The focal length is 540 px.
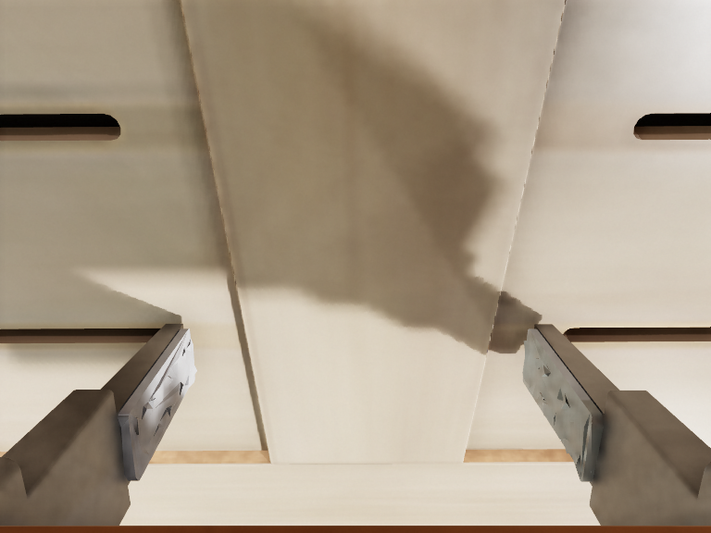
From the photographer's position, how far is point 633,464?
0.286 ft

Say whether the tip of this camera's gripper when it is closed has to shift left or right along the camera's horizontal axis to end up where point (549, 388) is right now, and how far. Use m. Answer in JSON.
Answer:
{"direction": "right", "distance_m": 0.042}

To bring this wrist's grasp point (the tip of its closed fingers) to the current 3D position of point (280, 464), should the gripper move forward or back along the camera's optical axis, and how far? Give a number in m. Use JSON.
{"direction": "forward", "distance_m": 0.035}

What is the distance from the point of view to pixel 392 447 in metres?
0.17

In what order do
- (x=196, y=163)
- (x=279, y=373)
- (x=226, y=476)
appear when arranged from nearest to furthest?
1. (x=196, y=163)
2. (x=279, y=373)
3. (x=226, y=476)

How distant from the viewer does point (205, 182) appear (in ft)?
0.37

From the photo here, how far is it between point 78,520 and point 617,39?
12.0cm

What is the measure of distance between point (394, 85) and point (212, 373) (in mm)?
96

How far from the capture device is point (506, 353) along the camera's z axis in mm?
146

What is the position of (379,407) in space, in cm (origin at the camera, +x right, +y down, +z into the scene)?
(0.7, 4.0, 15.4)

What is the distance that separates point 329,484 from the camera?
0.592 feet

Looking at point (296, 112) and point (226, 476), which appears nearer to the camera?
point (296, 112)

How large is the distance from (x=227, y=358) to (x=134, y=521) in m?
0.10

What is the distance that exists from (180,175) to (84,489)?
60 mm

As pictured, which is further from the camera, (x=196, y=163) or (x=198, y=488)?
(x=198, y=488)

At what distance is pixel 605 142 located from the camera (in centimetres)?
10.7

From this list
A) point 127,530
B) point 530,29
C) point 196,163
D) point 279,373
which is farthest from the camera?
point 279,373

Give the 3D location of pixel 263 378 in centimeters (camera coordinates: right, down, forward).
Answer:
(-2.5, 3.0, 14.5)

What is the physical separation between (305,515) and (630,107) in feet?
0.55

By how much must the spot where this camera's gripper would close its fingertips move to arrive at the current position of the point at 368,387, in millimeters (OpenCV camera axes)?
(3, 11, 11)

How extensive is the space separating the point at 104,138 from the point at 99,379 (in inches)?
3.04

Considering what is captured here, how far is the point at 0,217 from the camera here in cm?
11.8

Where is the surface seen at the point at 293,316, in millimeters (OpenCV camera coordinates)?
(-15, 12, 130)

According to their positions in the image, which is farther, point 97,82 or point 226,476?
point 226,476

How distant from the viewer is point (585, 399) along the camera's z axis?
103mm

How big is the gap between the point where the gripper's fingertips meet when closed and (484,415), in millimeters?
52

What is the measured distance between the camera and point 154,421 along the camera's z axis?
11.0 cm
